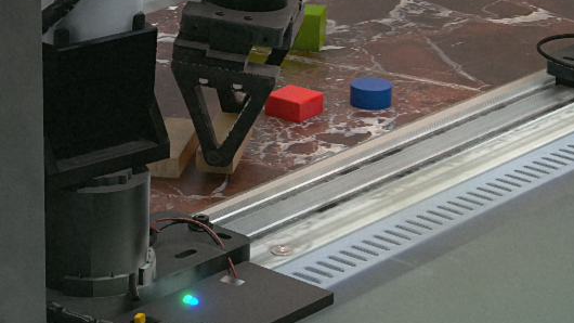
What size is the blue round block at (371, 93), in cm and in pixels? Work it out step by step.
Real span ≈ 3.0 cm
Endpoints: (350, 93), (391, 93)
Apparent span = 391 - 350 = 41 px
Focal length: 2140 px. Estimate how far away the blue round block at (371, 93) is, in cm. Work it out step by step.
Distance from the camera = focal length * real span / apparent span = 2140 * 3.0 / 41 = 156.6 cm
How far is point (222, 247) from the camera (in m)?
1.23
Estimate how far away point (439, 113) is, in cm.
153.1
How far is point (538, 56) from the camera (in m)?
1.67
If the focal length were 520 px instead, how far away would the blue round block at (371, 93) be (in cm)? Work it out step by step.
Distance from the camera = focal length * real span / apparent span = 520 * 3.0 / 41 = 38.0 cm
